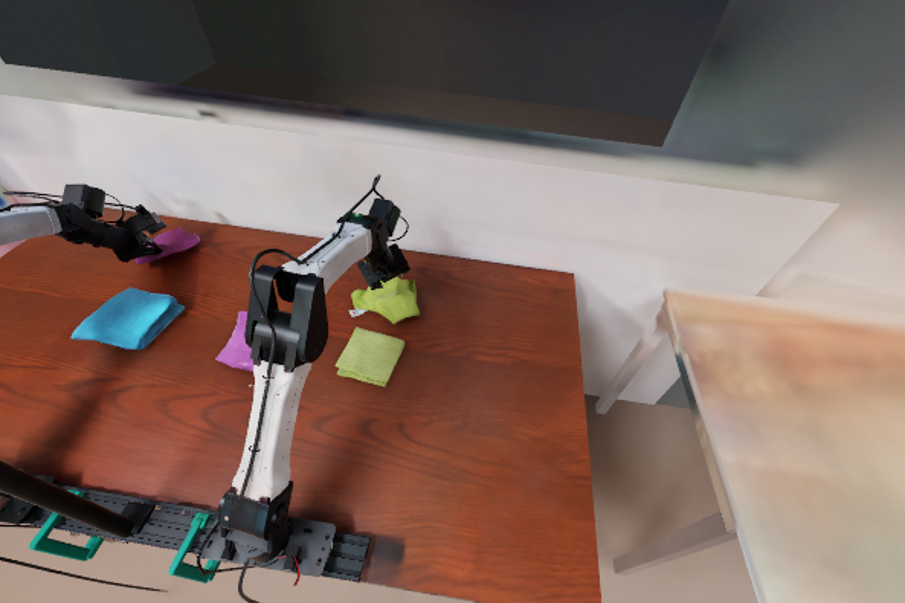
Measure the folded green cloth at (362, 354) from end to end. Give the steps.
True size ≈ 13.0 cm
Edge pixels: (343, 349), (396, 364)
Size in pixels = √((396 − 343)² + (364 − 349)²) = 55 px
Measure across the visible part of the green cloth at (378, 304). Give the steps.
True size ≈ 17.9 cm
Edge pixels: (351, 313), (416, 294)
Size in pixels = √((416 − 351)² + (313 − 294)²) = 68 px
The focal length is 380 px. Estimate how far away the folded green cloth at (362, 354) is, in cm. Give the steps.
Depth = focal length × true size / size in pixels = 380 × 13.0 / 55 = 89.8 cm
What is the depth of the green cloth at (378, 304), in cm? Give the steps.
Depth = focal length × true size / size in pixels = 380 × 17.9 / 68 = 100.0 cm
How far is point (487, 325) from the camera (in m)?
1.001
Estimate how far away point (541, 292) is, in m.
1.098
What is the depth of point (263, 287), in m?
0.513
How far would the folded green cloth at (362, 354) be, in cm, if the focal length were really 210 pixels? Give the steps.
Depth = focal length × true size / size in pixels = 210 × 13.0 / 55 = 49.6 cm
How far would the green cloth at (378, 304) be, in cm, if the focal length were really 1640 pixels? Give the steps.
Depth = focal length × true size / size in pixels = 1640 × 17.9 / 68 = 431.7 cm
